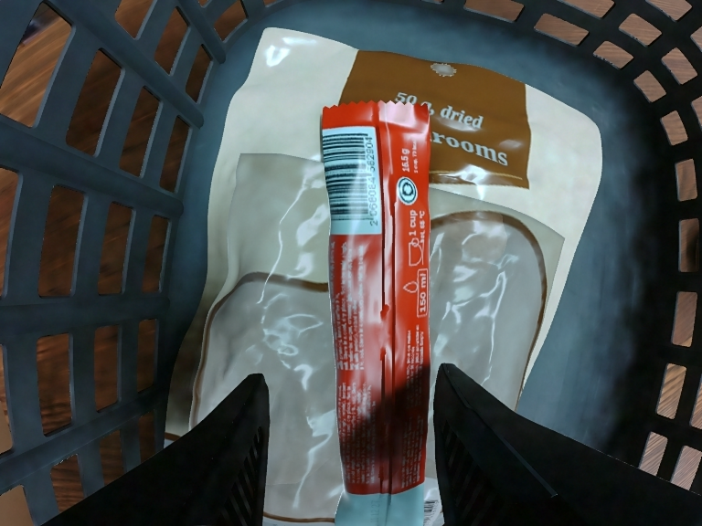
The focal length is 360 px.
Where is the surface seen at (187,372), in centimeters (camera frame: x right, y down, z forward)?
(-5.5, 3.7, 11.0)

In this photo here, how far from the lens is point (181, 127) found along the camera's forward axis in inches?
6.60

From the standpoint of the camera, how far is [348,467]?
0.099 metres

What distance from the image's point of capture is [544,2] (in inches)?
4.29

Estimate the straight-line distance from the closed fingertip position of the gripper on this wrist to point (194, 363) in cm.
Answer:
5.4

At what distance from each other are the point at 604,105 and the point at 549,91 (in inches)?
1.47

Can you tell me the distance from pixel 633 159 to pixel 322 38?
0.558 ft

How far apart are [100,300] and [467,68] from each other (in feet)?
0.479

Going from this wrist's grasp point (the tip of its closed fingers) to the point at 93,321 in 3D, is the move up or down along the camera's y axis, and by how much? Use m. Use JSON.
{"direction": "up", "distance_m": 0.019}

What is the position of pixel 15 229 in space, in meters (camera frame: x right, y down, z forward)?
(-0.070, -0.007, 0.052)

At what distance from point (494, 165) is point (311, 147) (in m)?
0.056

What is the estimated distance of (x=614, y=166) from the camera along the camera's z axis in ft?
0.484

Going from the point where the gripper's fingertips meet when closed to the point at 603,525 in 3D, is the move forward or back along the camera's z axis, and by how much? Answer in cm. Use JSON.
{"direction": "back", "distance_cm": 6.9}

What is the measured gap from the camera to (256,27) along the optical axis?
130 millimetres

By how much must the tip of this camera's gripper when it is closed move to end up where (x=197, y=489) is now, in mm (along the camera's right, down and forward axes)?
(-21, -3, -55)

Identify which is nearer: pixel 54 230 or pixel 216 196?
pixel 216 196

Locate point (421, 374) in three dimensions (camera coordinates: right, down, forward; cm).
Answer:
(2.1, 3.3, 10.3)

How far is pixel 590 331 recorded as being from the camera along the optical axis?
14.4cm

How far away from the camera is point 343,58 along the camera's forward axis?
0.119 m

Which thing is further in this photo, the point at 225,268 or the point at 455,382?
the point at 225,268

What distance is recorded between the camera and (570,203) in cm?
11.2

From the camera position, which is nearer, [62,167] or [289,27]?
[62,167]

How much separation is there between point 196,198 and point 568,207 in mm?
141

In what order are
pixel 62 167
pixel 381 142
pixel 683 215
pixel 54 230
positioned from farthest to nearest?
pixel 54 230 → pixel 683 215 → pixel 381 142 → pixel 62 167

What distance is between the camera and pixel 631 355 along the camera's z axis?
14.3cm

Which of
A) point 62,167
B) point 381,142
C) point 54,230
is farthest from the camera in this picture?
point 54,230

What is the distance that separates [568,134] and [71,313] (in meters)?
0.172
